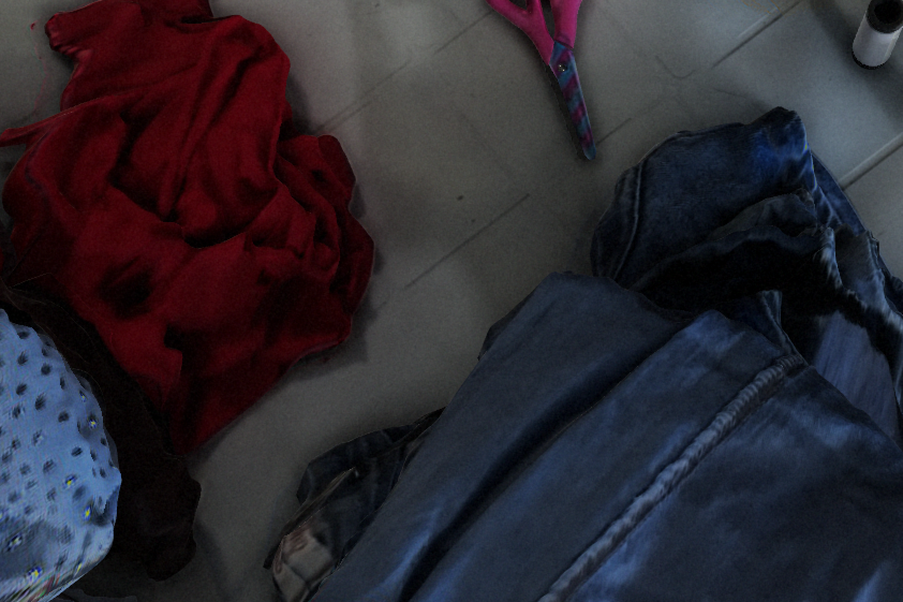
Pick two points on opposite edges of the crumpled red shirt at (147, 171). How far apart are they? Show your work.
True size: about 21.6 cm
Endpoints: (45, 32), (291, 367)
Size in pixels = sqrt((291 - 45)^2 + (367 - 32)^2) = 416 px
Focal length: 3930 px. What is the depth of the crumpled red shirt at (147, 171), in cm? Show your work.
Distance from the camera = focal length * true size / size in pixels = 3930 * 21.6 / 416 = 204.1 cm
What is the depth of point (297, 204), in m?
1.947
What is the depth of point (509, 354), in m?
1.878
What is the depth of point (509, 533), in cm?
181.4
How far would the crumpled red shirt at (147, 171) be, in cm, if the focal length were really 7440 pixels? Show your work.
Distance from the camera = focal length * true size / size in pixels = 7440 * 21.6 / 416 = 386.3 cm
